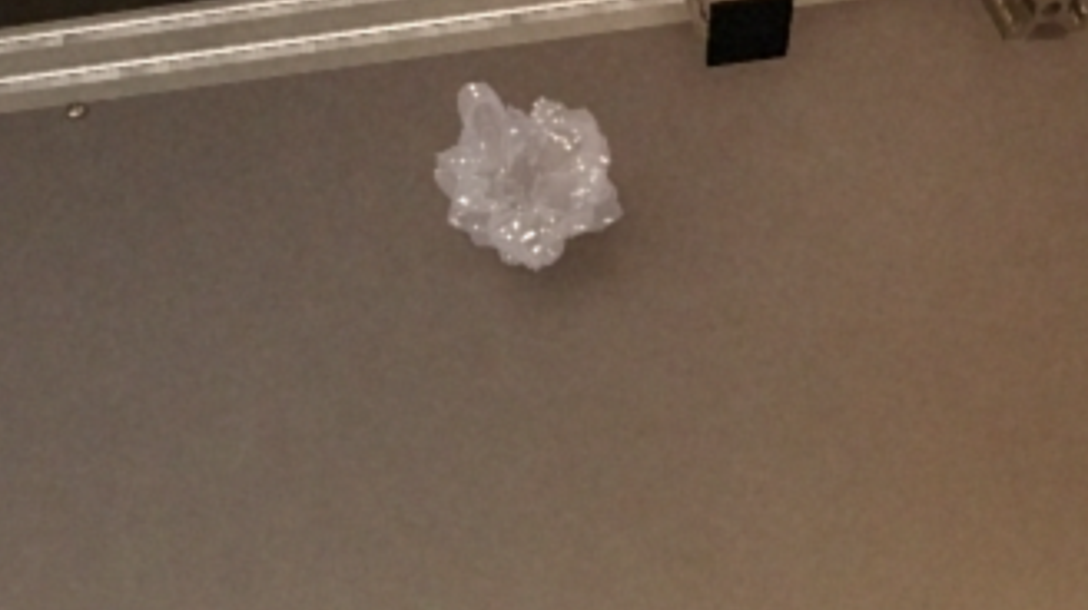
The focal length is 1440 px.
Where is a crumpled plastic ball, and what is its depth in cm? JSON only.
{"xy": [525, 183], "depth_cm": 47.3}
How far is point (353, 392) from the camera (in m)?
0.483
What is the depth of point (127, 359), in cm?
50.7
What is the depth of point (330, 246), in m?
0.529
